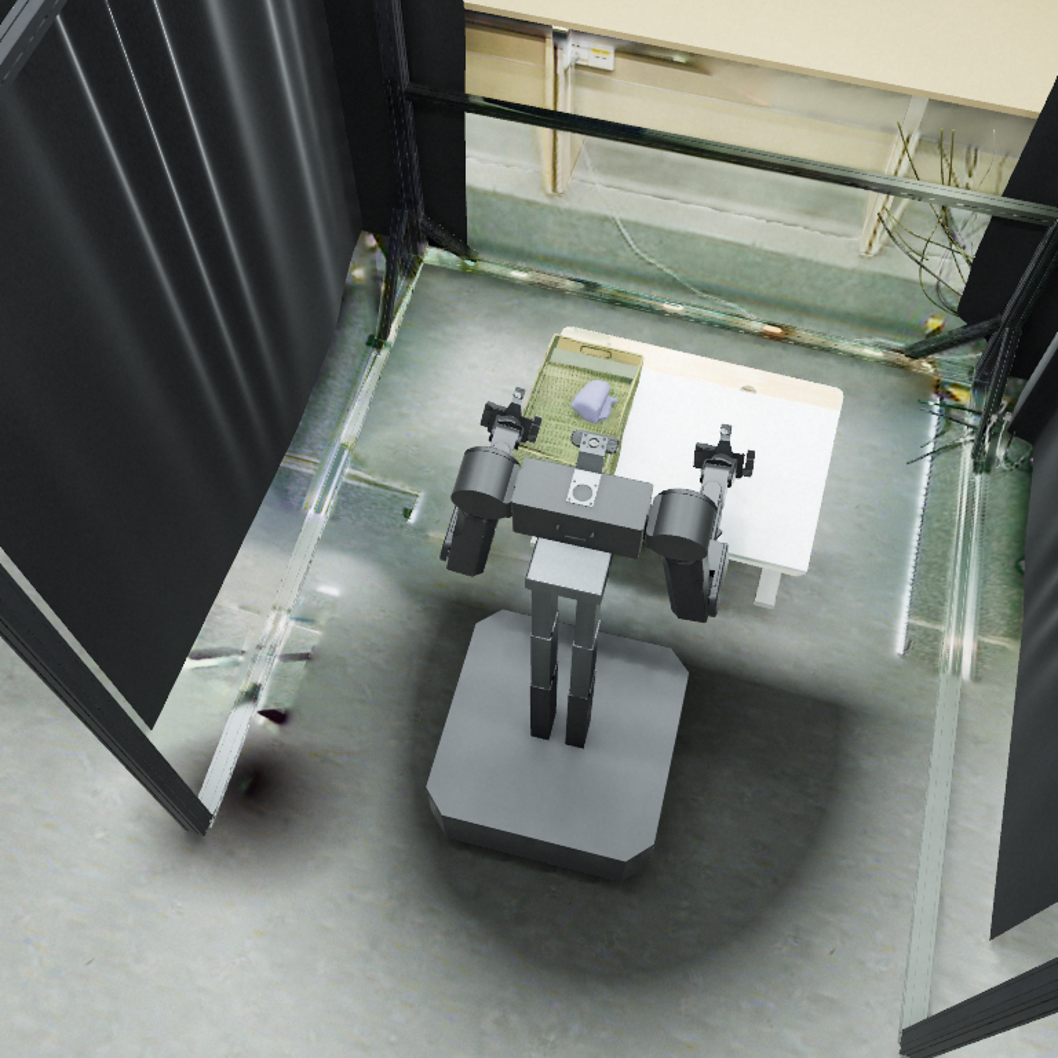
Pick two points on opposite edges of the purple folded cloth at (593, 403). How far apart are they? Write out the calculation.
Actual size ≈ 11.3 cm
Endpoints: (581, 416), (610, 387)
Size in pixels = √((610 - 581)² + (416 - 387)²) = 41 px
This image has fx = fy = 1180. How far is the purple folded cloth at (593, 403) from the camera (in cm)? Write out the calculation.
Depth = focal length · actual size / size in pixels = 1180 · 11.3 / 41 = 325.2 cm
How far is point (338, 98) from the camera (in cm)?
379.5
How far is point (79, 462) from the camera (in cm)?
262.7
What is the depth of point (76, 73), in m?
2.238
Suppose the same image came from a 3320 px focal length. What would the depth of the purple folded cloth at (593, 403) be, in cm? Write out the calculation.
Depth = focal length · actual size / size in pixels = 3320 · 11.3 / 41 = 915.0 cm
